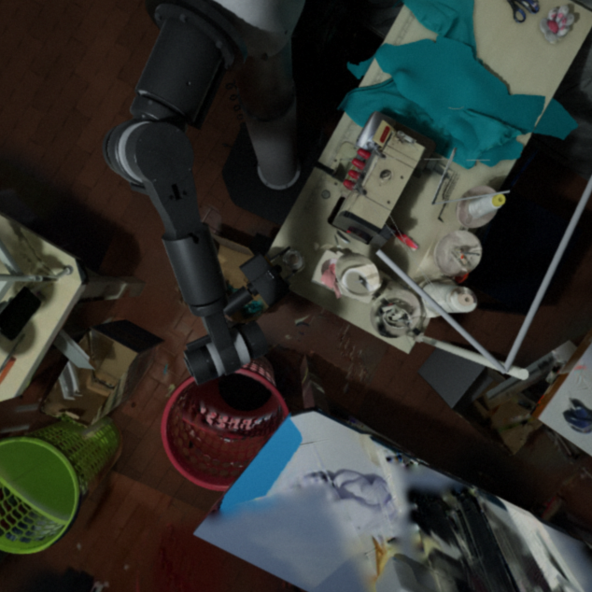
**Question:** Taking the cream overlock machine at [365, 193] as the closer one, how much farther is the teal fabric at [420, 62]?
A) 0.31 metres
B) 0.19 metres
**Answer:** B

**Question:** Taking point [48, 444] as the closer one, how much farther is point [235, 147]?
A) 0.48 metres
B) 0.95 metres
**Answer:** A

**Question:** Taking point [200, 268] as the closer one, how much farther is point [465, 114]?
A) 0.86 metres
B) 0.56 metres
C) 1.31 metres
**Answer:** B

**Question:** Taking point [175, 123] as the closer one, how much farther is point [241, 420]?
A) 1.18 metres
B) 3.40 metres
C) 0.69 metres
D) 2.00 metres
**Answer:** A

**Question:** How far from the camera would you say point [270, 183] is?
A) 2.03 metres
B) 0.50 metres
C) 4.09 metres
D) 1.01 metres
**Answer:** A

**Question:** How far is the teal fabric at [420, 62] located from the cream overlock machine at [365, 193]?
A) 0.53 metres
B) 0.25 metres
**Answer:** A

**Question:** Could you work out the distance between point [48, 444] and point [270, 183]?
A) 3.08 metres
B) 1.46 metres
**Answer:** B

